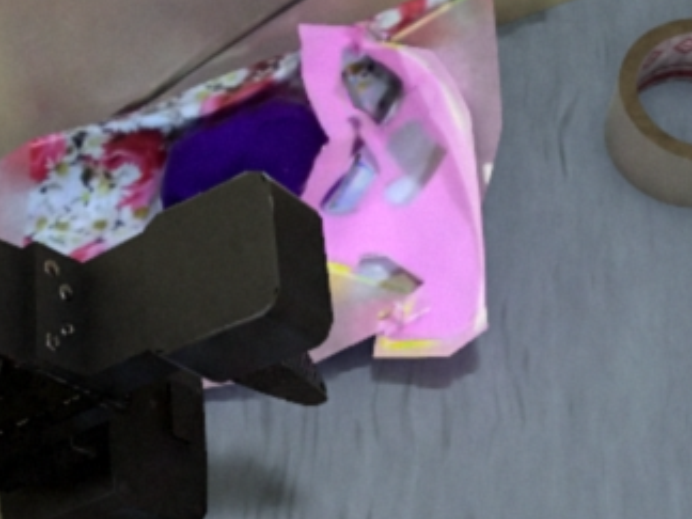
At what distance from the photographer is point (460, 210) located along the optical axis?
0.736m

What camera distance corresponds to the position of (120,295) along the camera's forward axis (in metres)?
0.429

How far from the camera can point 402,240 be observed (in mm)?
742

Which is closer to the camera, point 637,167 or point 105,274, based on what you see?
point 105,274

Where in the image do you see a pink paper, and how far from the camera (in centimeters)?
(428,236), 73.8 centimeters

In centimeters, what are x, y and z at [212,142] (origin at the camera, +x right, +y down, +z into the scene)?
(-6.5, -5.7, 72.4)

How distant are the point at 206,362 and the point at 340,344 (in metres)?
0.314

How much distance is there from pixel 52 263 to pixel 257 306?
7.2 centimetres

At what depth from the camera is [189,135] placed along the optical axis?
0.737m

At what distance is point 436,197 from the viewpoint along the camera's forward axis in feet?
2.438

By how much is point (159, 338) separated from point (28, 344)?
3.8 centimetres

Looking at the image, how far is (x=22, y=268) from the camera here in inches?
16.89

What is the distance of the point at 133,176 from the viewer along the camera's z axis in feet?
2.465

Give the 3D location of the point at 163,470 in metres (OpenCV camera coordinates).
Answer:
(-0.061, 0.070, 0.488)

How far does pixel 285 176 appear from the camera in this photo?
0.720 meters

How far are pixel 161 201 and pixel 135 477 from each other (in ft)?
0.935

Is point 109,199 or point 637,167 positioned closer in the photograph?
point 109,199
